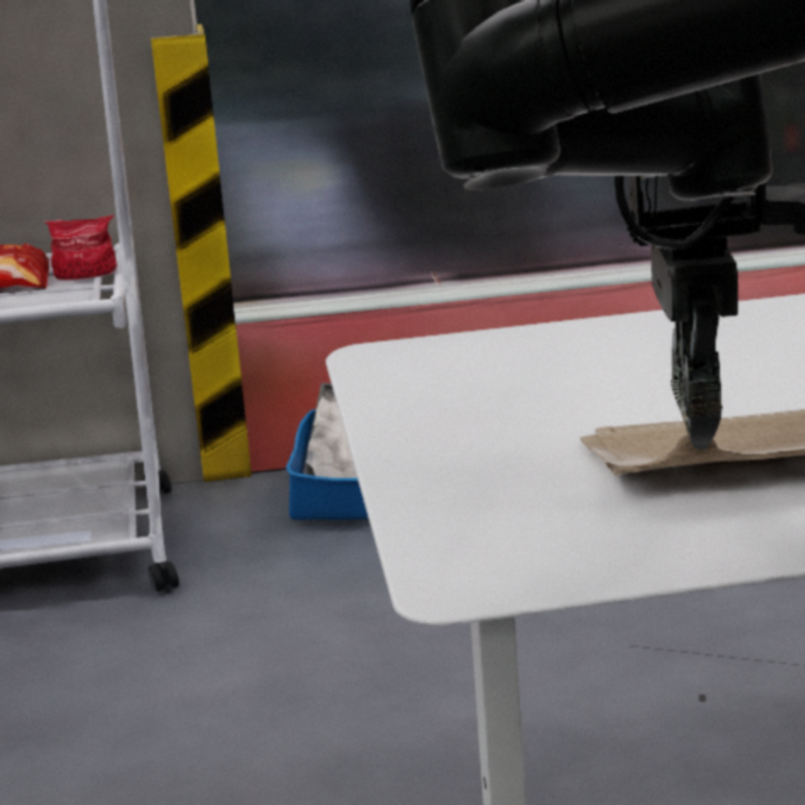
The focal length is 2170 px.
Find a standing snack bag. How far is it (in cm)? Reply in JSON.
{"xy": [70, 252], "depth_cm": 346.4}
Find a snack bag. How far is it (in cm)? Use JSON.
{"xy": [25, 262], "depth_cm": 344.5}
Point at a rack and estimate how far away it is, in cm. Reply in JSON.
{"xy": [90, 520], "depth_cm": 353.3}
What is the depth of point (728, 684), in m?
3.092
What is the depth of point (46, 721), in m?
3.093
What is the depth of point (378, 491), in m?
1.854
